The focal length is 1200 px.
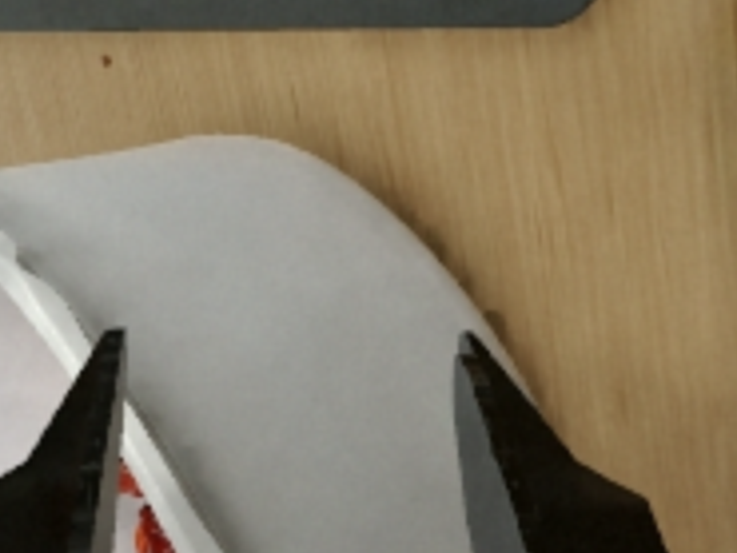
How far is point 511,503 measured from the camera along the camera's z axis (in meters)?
0.116

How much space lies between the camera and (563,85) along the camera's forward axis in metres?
0.220

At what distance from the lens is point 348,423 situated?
21.9cm

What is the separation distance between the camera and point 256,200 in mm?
243

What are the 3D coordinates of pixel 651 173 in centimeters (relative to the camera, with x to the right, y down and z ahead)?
(4.8, -1.8, 21.4)

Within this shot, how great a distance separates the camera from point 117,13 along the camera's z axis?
1.033 feet

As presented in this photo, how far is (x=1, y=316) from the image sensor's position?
359 millimetres

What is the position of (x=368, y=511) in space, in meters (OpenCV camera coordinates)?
(-0.001, 0.040, 0.214)

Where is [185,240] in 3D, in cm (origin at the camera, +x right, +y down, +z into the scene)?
(-3.5, -0.7, 22.7)

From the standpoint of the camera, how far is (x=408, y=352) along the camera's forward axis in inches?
9.19

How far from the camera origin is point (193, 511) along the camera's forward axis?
0.188m

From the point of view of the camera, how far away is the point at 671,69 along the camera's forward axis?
20.3 centimetres
